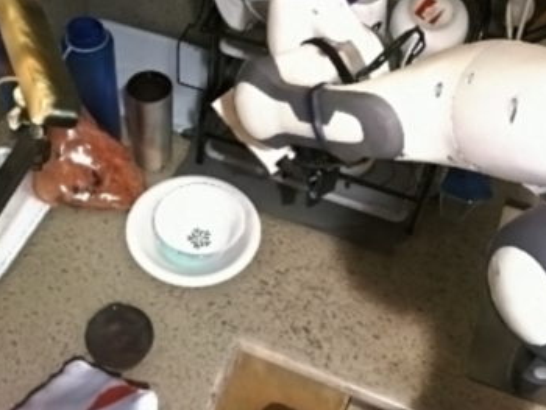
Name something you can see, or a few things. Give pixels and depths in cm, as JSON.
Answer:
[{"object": "white bowl", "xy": [197, 225], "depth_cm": 139.2}, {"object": "black dish rack", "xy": [211, 19], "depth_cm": 124.6}]

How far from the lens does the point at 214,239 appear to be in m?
1.377

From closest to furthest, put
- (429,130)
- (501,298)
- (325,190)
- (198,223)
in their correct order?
(501,298) → (429,130) → (325,190) → (198,223)

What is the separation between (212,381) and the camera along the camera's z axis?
48.80 inches

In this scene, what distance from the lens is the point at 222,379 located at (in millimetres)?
1245

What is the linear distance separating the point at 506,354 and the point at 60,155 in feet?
2.850

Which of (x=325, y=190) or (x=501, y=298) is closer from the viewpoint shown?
(x=501, y=298)

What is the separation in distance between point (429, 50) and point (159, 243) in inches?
21.50

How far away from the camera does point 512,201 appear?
1512 mm

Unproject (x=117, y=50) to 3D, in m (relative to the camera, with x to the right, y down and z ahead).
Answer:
(-0.322, -0.320, 1.633)

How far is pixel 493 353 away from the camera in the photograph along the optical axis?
149.1cm

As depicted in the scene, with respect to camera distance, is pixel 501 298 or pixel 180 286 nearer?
pixel 501 298

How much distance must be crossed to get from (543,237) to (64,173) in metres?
1.005

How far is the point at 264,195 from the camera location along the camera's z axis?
145.4cm

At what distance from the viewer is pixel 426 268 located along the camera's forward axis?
4.585 ft

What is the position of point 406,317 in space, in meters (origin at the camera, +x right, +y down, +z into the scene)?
(0.214, 0.181, 1.337)

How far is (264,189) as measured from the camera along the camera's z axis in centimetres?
146.3

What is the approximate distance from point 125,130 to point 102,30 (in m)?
0.277
